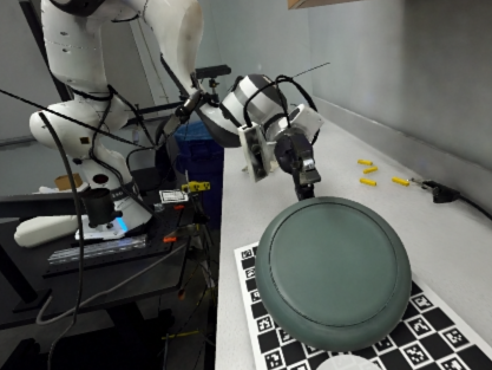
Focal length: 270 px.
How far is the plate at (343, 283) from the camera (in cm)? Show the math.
True size ≈ 23.3 cm
Edges: (254, 274), (411, 274)
Size in the image = 411 − 254 = 157 px
Distance from the camera = focal length × true size ÷ size in the image = 270 × 23.3 ÷ 157 = 40.1 cm
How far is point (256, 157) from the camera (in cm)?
55.2
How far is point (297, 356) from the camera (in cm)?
37.5
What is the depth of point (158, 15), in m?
0.506
